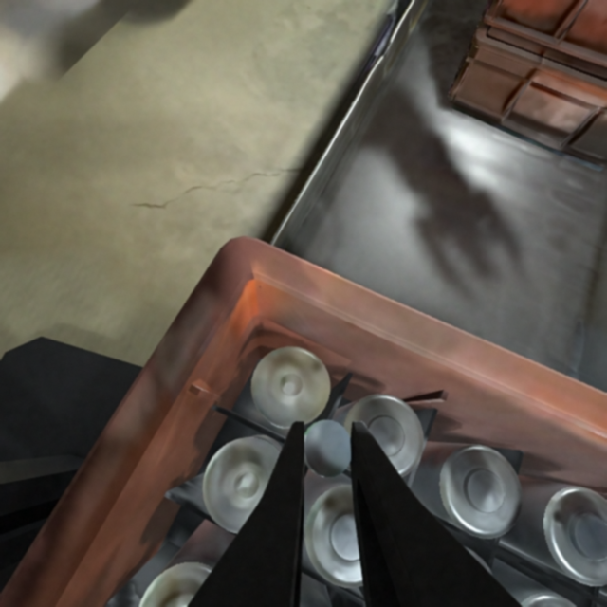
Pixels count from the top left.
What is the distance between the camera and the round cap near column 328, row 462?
about 103 mm
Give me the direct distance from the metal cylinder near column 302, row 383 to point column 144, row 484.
about 67 mm
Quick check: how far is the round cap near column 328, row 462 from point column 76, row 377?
about 971 mm
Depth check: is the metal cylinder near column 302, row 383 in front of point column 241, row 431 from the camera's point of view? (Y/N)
Y
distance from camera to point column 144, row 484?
about 126 mm
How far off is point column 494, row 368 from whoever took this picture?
about 123 mm
